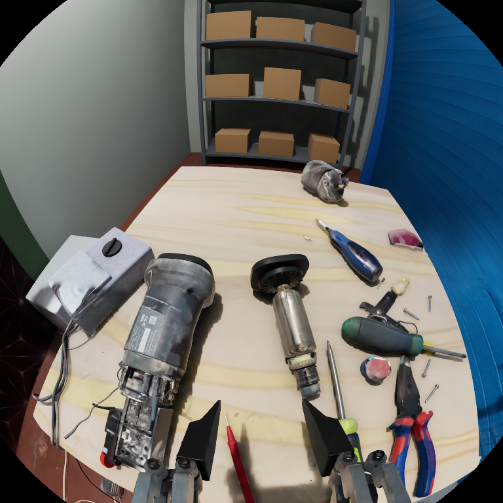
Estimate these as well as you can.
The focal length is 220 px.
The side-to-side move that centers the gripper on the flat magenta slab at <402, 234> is 30 cm right.
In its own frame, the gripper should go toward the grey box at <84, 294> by 22 cm left and 5 cm up.
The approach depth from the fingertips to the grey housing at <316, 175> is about 30 cm.
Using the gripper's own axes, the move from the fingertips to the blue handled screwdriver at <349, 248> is 14 cm right, 11 cm up and 18 cm forward.
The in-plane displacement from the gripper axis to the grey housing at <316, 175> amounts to 13 cm right and 28 cm up.
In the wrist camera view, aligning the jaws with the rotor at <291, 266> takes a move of 4 cm right and 9 cm up.
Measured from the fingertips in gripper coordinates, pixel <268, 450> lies 1 cm right, 9 cm down and 3 cm forward.
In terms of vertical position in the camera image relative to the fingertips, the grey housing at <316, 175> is further up.
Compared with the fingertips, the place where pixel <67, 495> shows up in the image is lower.
